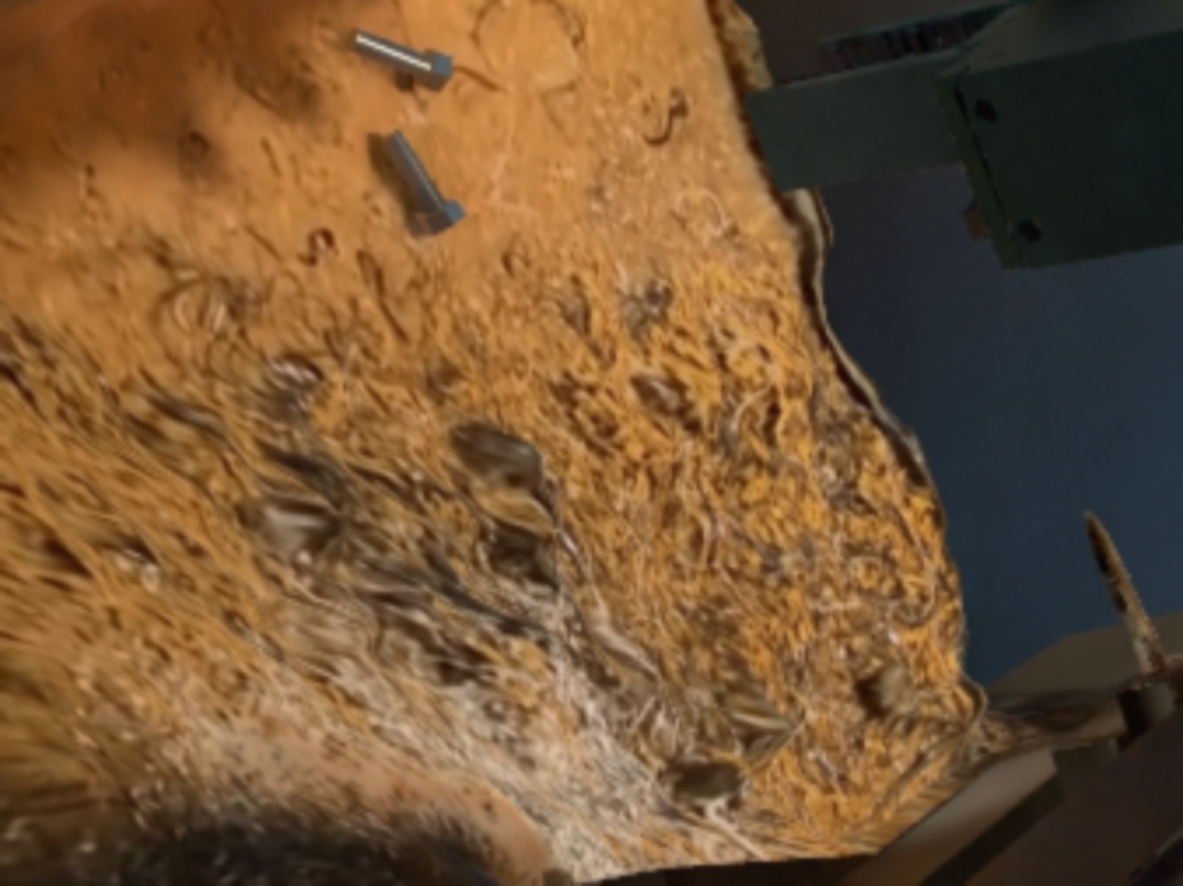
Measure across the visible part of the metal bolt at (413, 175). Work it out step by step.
Real size ≈ 2.7 cm
Edges: (388, 137), (448, 227)
Size in pixels = √((448 − 388)² + (227 − 137)²) = 108 px
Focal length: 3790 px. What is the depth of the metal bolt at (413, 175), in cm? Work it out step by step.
Distance from the camera = focal length × real size ÷ size in pixels = 3790 × 2.7 ÷ 108 = 94.8 cm
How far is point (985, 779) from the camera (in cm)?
77.6
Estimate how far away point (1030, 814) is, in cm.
74.8
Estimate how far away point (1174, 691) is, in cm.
74.5
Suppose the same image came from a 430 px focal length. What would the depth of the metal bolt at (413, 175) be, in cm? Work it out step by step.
Distance from the camera = focal length × real size ÷ size in pixels = 430 × 2.7 ÷ 108 = 10.8 cm
